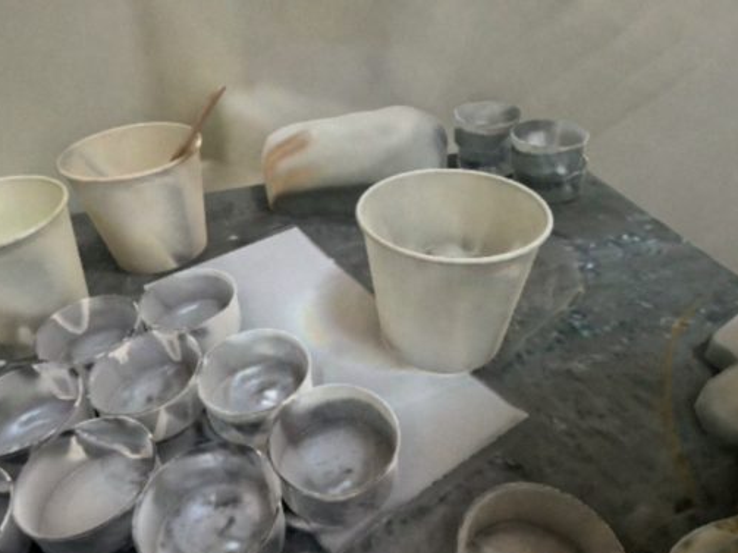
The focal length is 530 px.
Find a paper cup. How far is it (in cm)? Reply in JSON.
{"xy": [167, 228], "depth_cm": 26.5}
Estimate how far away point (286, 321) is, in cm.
23.9
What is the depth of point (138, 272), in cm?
27.9
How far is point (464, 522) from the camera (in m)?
0.143
